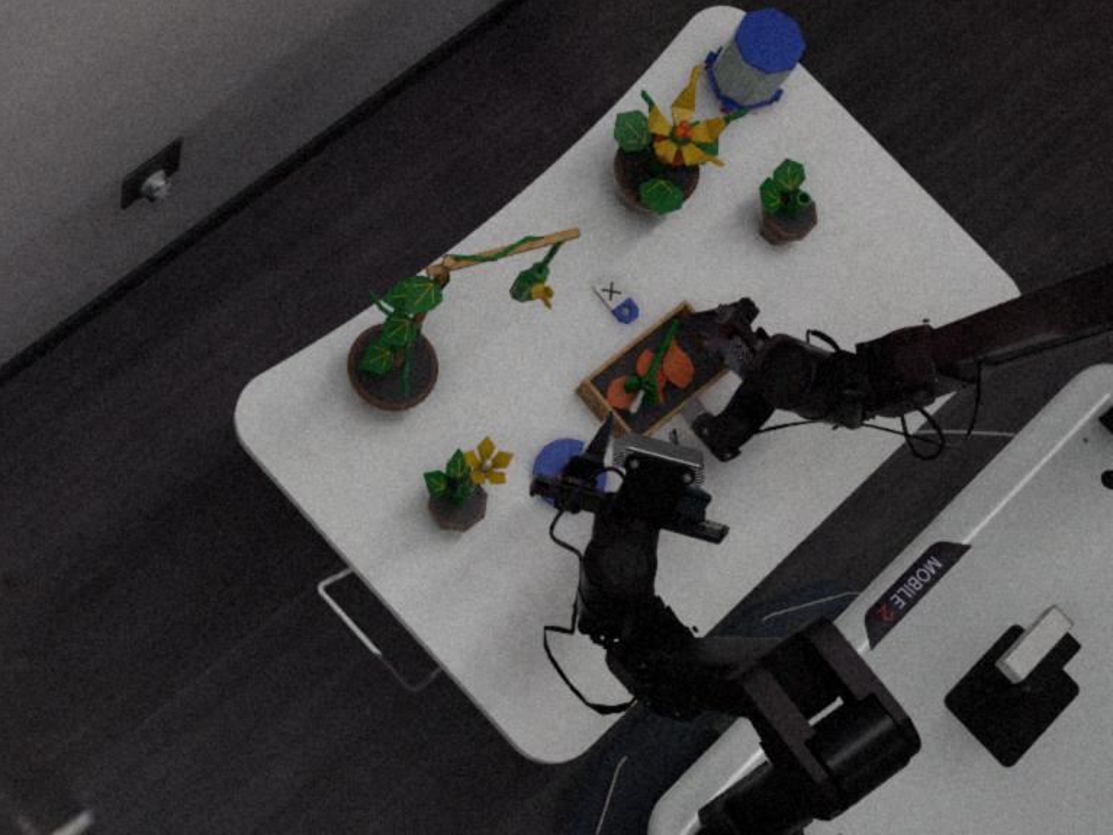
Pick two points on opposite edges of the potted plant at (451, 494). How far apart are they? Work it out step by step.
Physical size ~ 6.4 cm
Edges: (437, 470), (471, 528)
Apparent size = sqrt((471 - 437)**2 + (528 - 470)**2) = 67 px
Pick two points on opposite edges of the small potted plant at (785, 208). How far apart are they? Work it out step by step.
Physical size ~ 8.1 cm
Edges: (780, 164), (790, 243)
Apparent size = sqrt((790 - 780)**2 + (243 - 164)**2) = 80 px
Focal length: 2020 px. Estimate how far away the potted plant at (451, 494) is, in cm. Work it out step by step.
Distance = focal length * physical size / apparent size = 2020 * 6.4 / 67 = 193.0 cm
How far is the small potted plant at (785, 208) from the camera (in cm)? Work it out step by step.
Distance = focal length * physical size / apparent size = 2020 * 8.1 / 80 = 204.5 cm
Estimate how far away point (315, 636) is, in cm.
252.9
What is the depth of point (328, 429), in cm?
191.9
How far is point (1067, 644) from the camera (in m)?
1.75
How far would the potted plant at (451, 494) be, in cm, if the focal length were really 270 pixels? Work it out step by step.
Distance = focal length * physical size / apparent size = 270 * 6.4 / 67 = 25.8 cm
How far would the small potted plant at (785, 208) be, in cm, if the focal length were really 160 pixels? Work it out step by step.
Distance = focal length * physical size / apparent size = 160 * 8.1 / 80 = 16.2 cm
